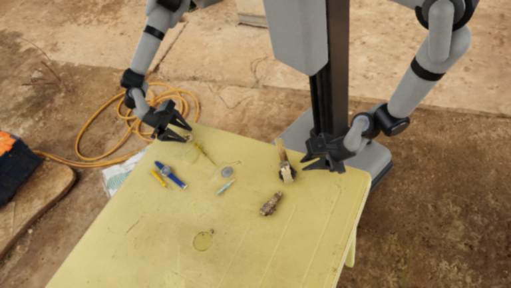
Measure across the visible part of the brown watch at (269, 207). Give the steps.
True span ~ 8.0 cm
Endpoints: (262, 215), (283, 194)
Span in pixels = sqrt((283 - 262)**2 + (215 - 194)**2) = 30 px
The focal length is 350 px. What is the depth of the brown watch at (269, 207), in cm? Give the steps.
Depth = focal length * true span / span in pixels = 350 * 8.0 / 30 = 93.3 cm
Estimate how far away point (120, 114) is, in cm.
228.3
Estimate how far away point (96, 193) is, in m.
1.932
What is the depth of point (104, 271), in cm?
91.5
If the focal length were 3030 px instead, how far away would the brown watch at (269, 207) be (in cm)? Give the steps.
Depth = focal length * true span / span in pixels = 3030 * 8.0 / 30 = 808.0 cm
